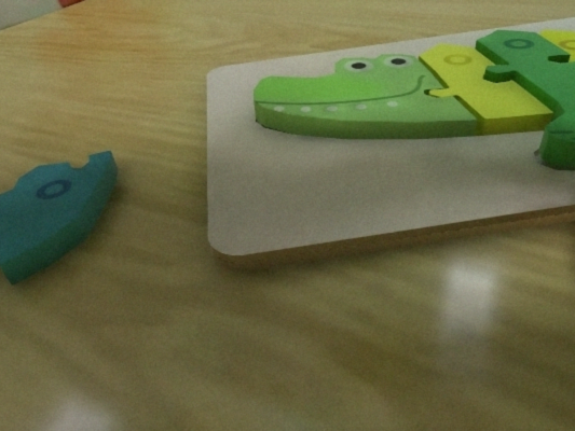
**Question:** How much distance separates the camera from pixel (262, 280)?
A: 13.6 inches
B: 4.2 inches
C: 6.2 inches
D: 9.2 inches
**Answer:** B: 4.2 inches

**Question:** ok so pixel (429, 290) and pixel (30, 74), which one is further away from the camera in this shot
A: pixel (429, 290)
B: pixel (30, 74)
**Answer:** B: pixel (30, 74)

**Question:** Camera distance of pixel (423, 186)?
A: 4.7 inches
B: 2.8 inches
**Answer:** A: 4.7 inches

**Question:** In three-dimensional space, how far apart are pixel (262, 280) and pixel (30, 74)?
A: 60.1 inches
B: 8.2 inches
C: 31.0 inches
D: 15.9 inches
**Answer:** B: 8.2 inches

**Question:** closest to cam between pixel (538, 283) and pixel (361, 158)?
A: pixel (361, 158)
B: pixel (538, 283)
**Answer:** B: pixel (538, 283)

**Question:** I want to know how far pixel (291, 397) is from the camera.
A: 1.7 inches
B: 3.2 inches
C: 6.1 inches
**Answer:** B: 3.2 inches

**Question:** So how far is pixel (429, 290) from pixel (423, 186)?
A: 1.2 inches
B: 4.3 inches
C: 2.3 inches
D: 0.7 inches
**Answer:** A: 1.2 inches

